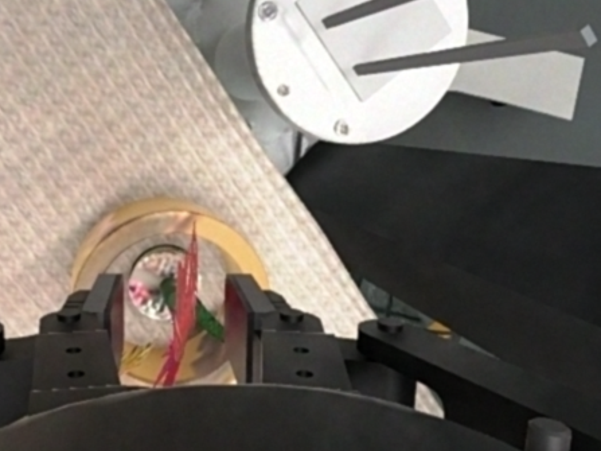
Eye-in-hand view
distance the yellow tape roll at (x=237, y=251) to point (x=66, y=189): 10 centimeters
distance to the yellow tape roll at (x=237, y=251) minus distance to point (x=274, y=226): -5 centimeters
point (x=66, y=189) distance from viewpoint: 30 centimeters
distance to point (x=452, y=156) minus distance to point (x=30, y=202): 47 centimeters
